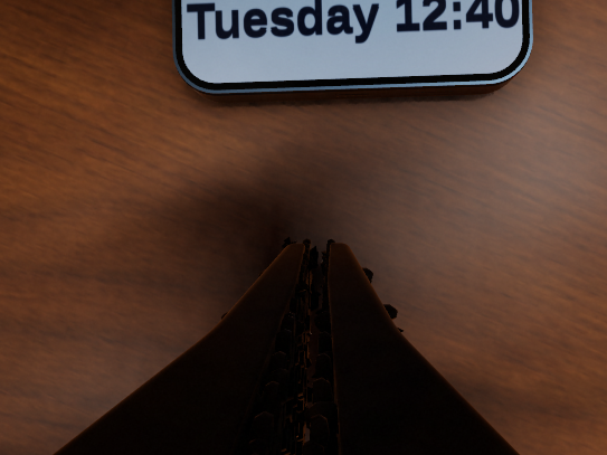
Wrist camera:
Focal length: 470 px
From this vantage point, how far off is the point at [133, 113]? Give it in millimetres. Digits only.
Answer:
114
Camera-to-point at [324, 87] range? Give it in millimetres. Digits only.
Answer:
99
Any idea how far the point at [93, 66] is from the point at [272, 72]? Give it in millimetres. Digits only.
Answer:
45
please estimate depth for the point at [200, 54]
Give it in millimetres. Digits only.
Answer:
102
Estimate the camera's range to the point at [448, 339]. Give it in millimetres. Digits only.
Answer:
105
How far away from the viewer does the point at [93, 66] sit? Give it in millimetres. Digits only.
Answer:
115
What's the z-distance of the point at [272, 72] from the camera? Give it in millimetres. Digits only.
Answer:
100
